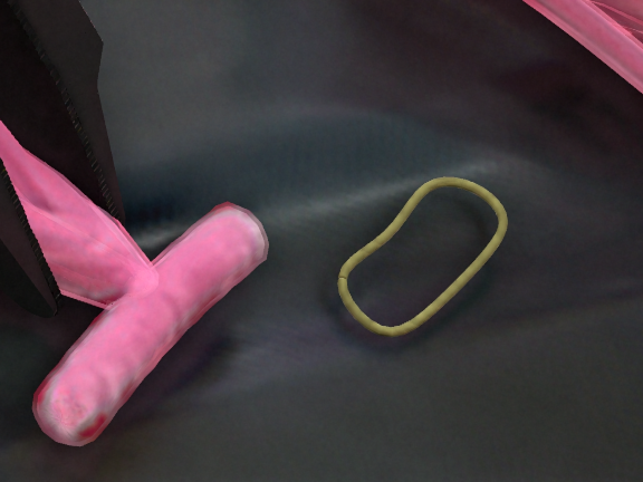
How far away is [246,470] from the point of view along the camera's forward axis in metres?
0.579

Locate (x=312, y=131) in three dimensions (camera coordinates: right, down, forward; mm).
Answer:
(-2, -20, 621)

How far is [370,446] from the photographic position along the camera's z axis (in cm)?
58.5

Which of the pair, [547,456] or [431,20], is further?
[431,20]

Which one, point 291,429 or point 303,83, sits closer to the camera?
point 291,429

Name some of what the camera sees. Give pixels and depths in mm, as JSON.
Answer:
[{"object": "yellow rubber band", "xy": [442, 300], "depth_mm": 601}]

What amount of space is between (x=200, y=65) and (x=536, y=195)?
66 mm

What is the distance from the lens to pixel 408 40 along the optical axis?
2.084ft

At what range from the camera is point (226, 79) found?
62.4 centimetres

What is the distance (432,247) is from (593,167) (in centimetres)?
3.7

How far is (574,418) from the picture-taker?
0.595 m

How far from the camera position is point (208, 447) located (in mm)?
580

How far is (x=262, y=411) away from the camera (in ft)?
1.922

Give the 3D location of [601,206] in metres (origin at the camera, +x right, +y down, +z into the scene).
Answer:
(0.051, -0.006, 0.625)

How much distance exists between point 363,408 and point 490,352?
1.05 inches

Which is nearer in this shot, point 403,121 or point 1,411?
point 1,411

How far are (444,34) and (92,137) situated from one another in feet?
0.282

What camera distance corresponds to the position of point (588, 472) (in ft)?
1.932
